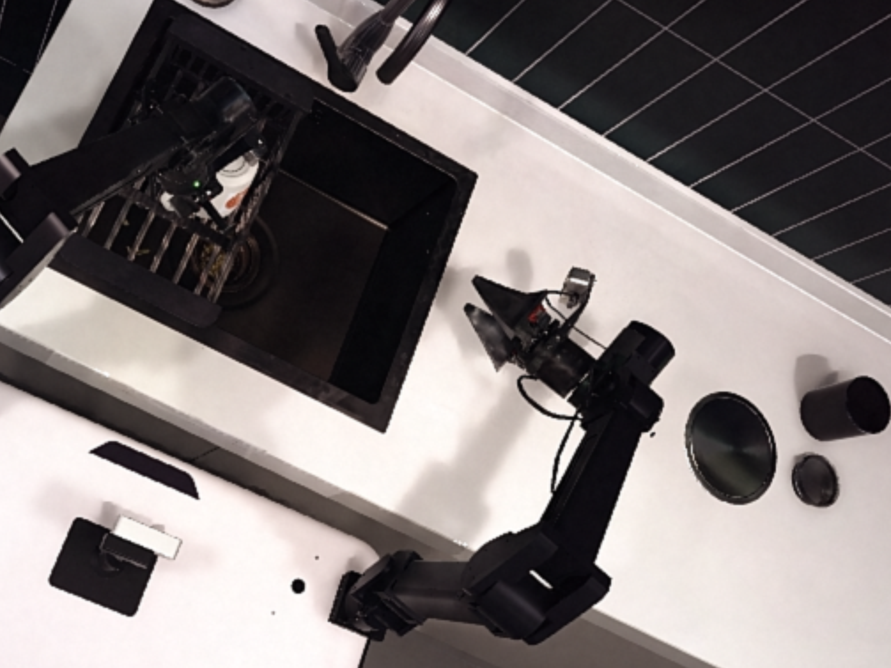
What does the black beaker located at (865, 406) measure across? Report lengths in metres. Just about 0.08 m.
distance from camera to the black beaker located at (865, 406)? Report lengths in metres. Around 1.71 m.
